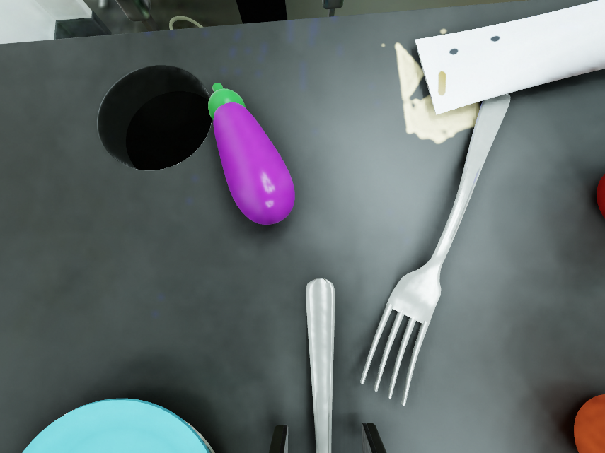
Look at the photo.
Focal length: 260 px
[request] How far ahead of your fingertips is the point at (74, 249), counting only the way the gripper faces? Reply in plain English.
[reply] About 1.2 cm, forward only.
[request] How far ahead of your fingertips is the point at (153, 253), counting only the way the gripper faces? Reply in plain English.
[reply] About 1.1 cm, forward only.
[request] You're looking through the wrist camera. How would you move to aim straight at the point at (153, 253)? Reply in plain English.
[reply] Just 9.7 cm left and 9.2 cm up.
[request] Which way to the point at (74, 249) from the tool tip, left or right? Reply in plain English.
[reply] Left, that's it.
